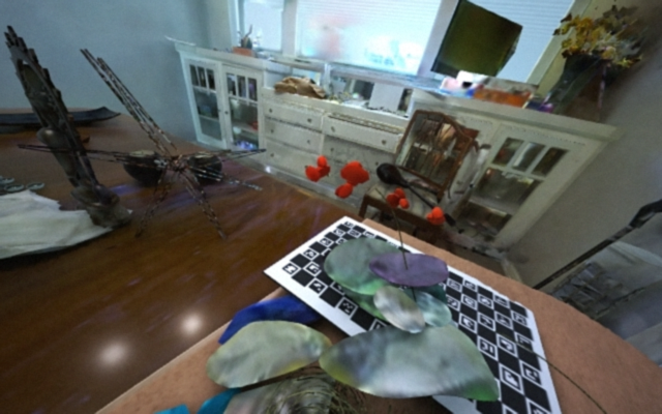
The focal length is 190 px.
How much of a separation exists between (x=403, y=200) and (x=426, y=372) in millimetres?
136

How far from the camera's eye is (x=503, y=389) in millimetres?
179

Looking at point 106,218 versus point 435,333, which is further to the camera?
point 106,218

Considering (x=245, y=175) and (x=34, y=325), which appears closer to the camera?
(x=34, y=325)

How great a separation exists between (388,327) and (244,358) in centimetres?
11.9

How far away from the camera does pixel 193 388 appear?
162mm

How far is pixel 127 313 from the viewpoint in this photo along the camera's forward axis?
0.658 feet

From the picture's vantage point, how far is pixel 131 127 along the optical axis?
61.9 cm

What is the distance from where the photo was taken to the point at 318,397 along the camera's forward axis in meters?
0.148

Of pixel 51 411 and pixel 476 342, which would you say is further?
pixel 476 342

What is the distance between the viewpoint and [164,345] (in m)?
0.184

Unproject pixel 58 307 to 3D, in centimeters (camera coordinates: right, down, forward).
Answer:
(-27.4, 10.1, 19.4)

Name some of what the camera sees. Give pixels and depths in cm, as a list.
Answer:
- black curved tray (88, 116): 60.4 cm
- dark metal sculpture (62, 136): 22.1 cm
- white crumpled tissue (42, 232): 23.8 cm
- wire star ornament (109, 84): 17.2 cm
- artificial leaves (419, 342): 15.1 cm

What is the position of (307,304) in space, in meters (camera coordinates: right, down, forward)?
(-0.025, 0.104, 0.205)

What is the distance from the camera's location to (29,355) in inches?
6.44

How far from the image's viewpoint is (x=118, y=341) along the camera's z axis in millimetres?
181

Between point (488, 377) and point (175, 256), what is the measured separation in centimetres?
35.5

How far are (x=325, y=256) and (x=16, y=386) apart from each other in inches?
10.36
